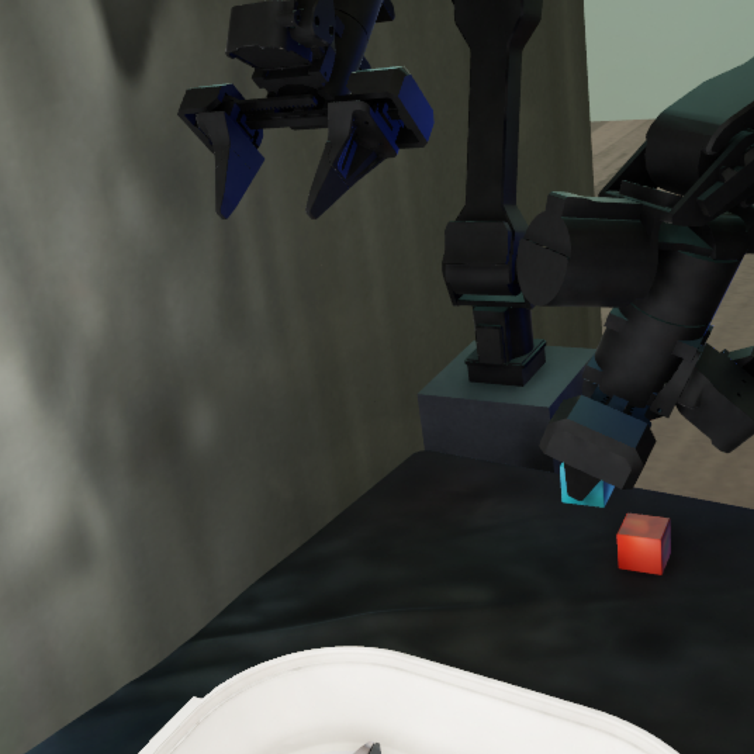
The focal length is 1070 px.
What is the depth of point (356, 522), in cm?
90.4
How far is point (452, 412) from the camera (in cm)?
109.7
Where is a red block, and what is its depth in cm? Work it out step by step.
Position in the image: (636, 529)
Opposite edges: (640, 572), (647, 515)
Size in the image = sqrt((647 - 640)^2 + (572 - 515)^2) = 57 px
Actual size: about 4.2 cm
Distance from the camera = focal length * actual size / size in the image = 1070 * 4.2 / 57 = 78.8 cm
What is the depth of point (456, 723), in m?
0.63
